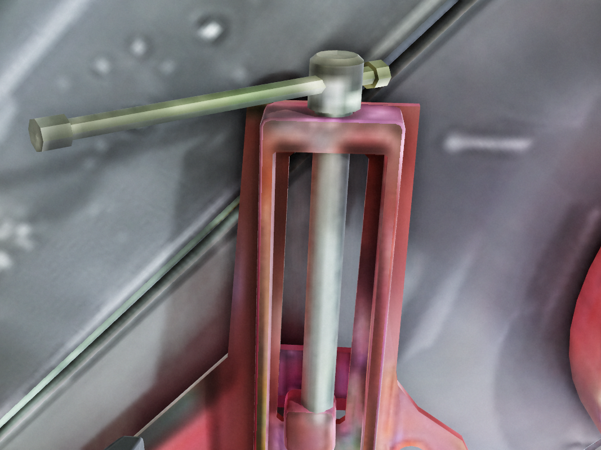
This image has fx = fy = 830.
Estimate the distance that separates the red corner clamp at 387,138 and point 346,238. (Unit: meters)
Around 0.035 meters, point to point.
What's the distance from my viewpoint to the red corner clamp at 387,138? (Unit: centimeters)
14.0 centimeters or so.
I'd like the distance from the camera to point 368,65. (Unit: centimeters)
Approximately 14.2 centimeters.
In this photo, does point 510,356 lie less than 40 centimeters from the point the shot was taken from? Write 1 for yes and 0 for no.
1
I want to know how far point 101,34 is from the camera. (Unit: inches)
Depth: 5.5 inches.
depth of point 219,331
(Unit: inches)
It's 7.0 inches away.
